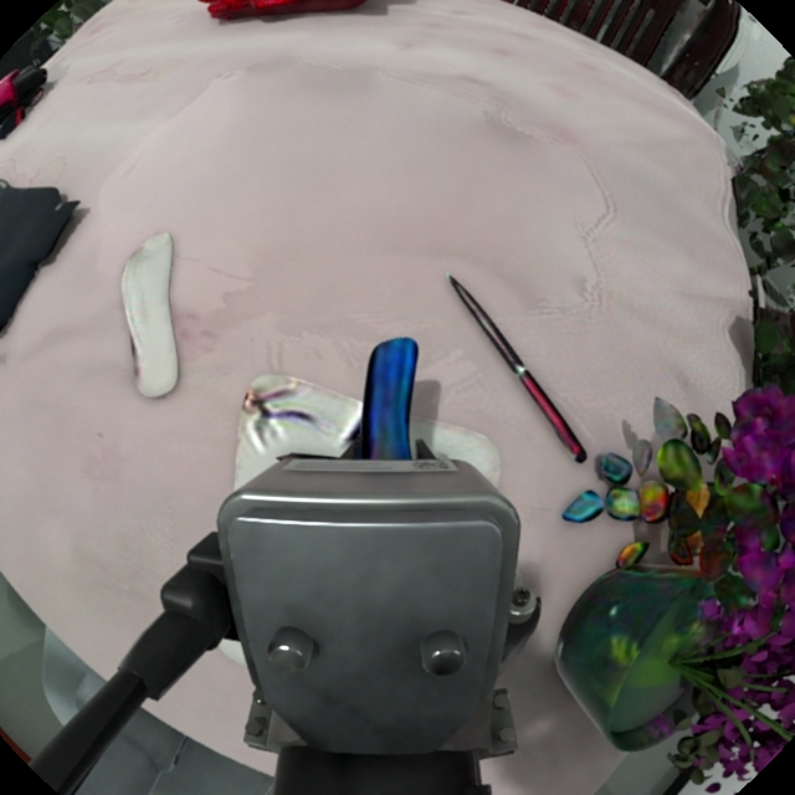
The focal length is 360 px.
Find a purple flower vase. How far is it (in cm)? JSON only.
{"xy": [644, 686], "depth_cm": 17.7}
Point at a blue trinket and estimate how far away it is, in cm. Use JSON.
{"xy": [390, 359], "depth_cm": 19.0}
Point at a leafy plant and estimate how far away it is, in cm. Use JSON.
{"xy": [739, 183], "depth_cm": 35.2}
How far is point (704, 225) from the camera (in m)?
0.35
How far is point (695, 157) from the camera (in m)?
0.35
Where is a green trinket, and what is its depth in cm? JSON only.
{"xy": [620, 504], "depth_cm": 27.3}
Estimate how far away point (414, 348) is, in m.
0.19
